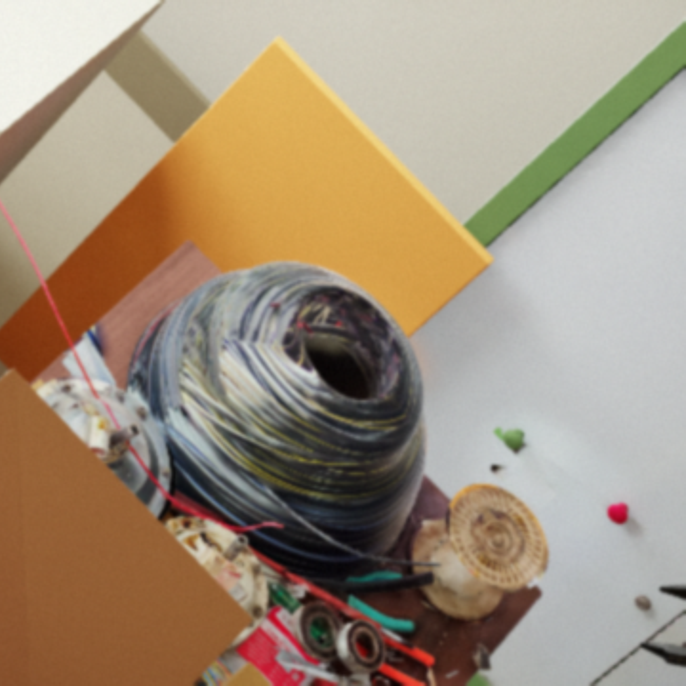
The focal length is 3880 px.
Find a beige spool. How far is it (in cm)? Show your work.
Pixel: (504, 557)
Edges: (422, 596), (531, 511)
Size in pixels = √((531 − 422)² + (596 − 511)²) = 138 px
True size ≈ 16.9 cm
Depth = focal length × true size ÷ size in pixels = 3880 × 16.9 ÷ 138 = 475.2 cm
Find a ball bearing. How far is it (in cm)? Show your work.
Pixel: (370, 639)
Edges: (362, 619), (362, 674)
Size in pixels = 674 − 619 = 55 px
True size ≈ 6.6 cm
Depth = focal length × true size ÷ size in pixels = 3880 × 6.6 ÷ 55 = 465.6 cm
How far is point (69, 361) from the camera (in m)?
4.568
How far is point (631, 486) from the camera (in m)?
5.111
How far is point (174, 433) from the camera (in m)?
4.507
